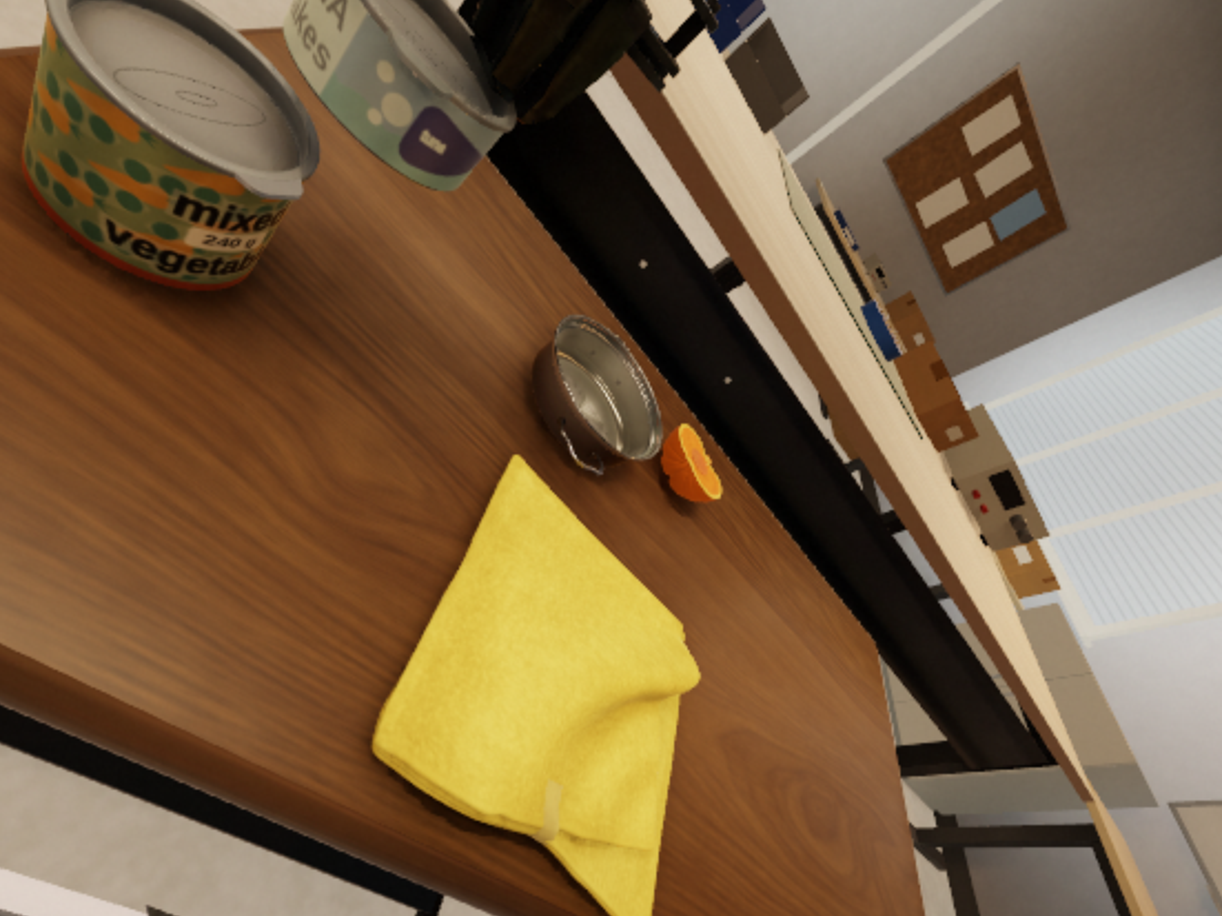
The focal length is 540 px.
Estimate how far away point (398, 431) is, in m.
0.231
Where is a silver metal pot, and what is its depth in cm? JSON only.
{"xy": [573, 364], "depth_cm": 36.0}
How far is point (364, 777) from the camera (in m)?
0.171
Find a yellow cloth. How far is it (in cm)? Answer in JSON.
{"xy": [591, 655], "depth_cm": 24.7}
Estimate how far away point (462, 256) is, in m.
0.314
